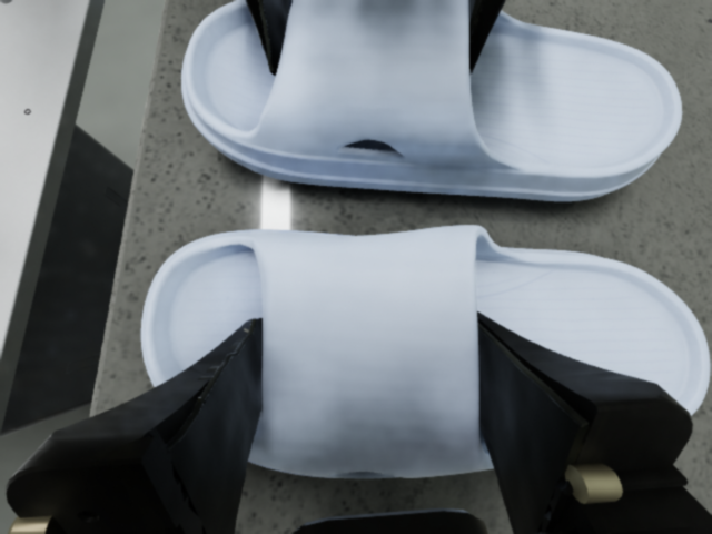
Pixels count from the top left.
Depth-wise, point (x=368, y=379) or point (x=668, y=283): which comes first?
point (x=368, y=379)
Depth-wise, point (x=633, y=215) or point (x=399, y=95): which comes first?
point (x=399, y=95)
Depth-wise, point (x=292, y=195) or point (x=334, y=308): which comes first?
point (x=334, y=308)
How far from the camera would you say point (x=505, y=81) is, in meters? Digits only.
0.156
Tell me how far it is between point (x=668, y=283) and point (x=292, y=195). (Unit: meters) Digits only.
0.216
